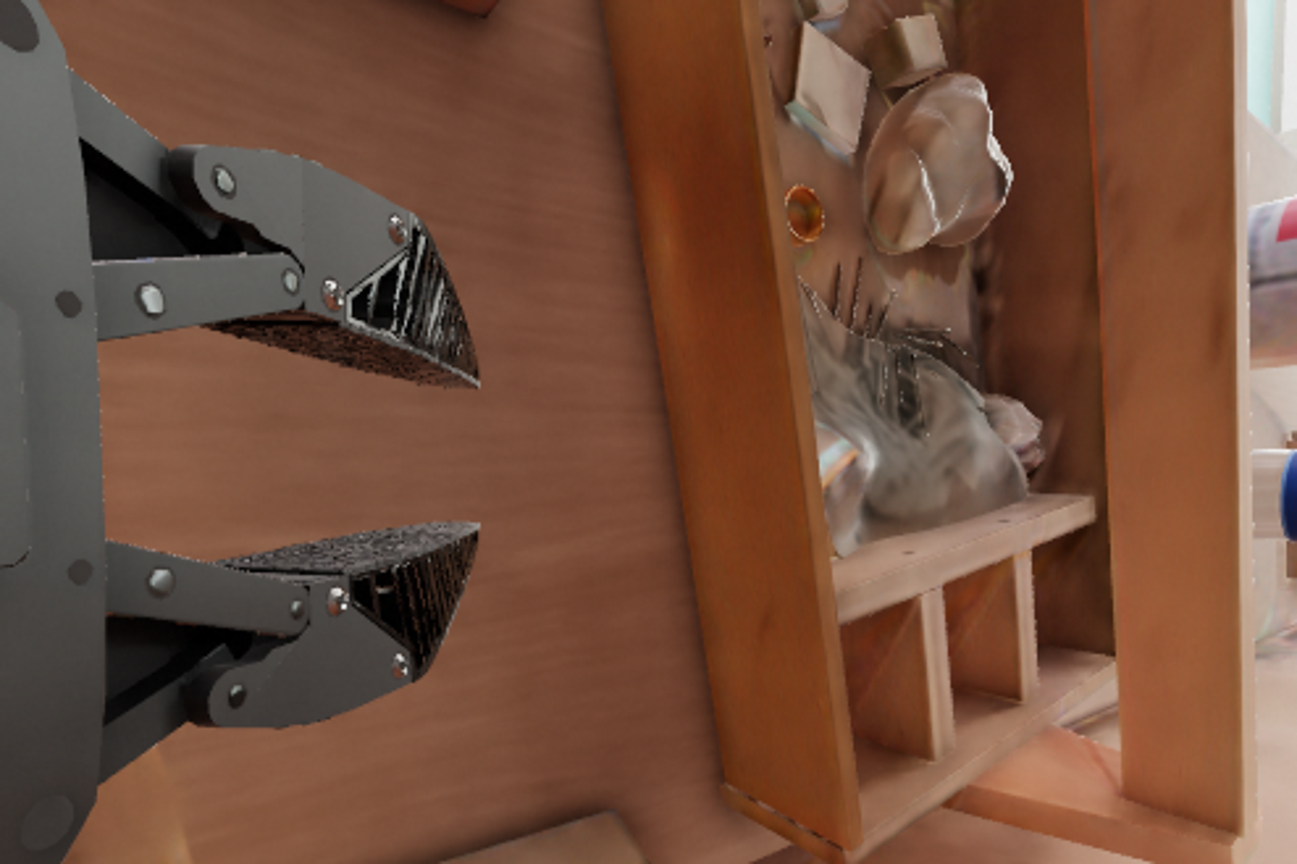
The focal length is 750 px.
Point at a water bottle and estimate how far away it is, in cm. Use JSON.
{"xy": [1295, 484], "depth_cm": 60.2}
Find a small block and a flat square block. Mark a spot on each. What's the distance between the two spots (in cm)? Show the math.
Small block: at (901, 45), depth ≈ 40.8 cm
Flat square block: at (841, 98), depth ≈ 40.2 cm
Gap in the image plane ≈ 4.6 cm
Depth gap = 40.8 − 40.2 = 0.6 cm
Distance = √(gap in the image plane² + depth gap²) = √(4.6² + 0.6²) = 4.6 cm
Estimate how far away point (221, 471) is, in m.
0.25
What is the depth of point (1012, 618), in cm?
43.4
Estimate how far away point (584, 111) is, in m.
0.33
